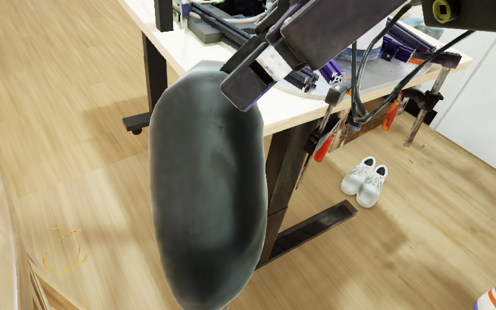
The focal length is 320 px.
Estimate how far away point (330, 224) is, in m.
1.250
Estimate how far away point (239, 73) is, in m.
0.184
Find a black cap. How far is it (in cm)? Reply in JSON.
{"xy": [217, 147], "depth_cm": 21.0}
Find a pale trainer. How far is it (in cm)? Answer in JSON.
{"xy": [355, 181], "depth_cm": 152.1}
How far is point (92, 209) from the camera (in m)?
1.309
